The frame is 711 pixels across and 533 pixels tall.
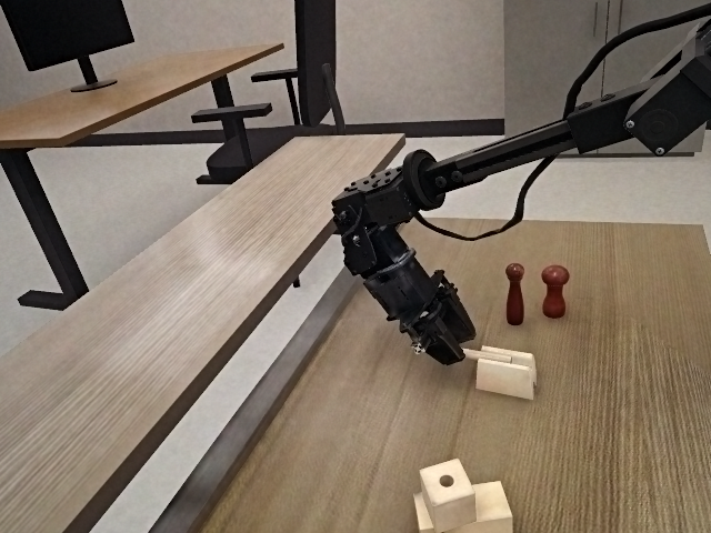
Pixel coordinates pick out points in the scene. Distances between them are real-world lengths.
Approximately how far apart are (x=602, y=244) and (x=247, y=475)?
0.52 meters

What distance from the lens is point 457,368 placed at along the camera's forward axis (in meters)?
0.55

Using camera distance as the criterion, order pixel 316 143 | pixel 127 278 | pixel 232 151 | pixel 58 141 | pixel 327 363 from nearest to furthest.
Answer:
1. pixel 127 278
2. pixel 327 363
3. pixel 316 143
4. pixel 58 141
5. pixel 232 151

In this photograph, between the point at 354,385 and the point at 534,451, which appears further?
the point at 354,385

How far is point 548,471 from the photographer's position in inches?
17.05

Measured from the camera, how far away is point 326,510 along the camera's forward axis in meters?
0.43

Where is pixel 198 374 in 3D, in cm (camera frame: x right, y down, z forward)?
(-11.0, 7.5, 38.6)

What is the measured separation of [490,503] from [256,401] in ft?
0.84

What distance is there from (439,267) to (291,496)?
36.9 centimetres

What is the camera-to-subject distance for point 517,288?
574 mm

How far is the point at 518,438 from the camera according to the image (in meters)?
0.47

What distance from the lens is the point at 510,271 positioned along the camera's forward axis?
0.56 metres

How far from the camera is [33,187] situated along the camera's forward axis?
1969 millimetres

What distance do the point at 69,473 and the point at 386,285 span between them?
285mm

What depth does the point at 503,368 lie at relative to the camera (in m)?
0.49

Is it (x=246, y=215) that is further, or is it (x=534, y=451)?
(x=246, y=215)

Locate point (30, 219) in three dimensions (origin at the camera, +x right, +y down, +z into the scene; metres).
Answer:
(-1.186, -0.172, 2.023)
